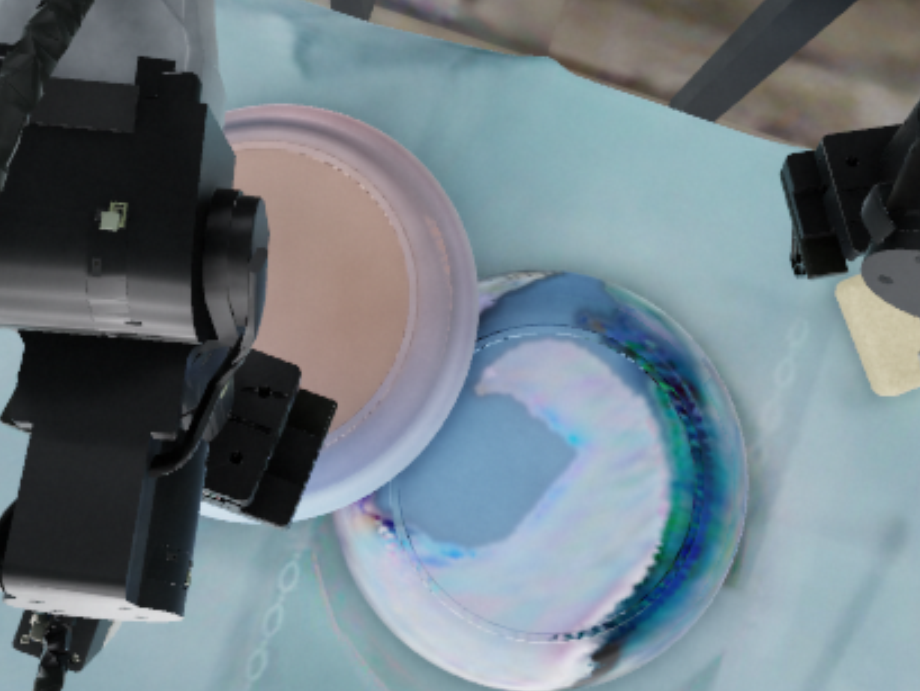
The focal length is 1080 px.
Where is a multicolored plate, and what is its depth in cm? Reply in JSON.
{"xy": [608, 489], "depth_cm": 62.8}
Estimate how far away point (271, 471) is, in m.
0.476
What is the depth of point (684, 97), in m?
1.354
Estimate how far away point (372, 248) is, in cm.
61.0
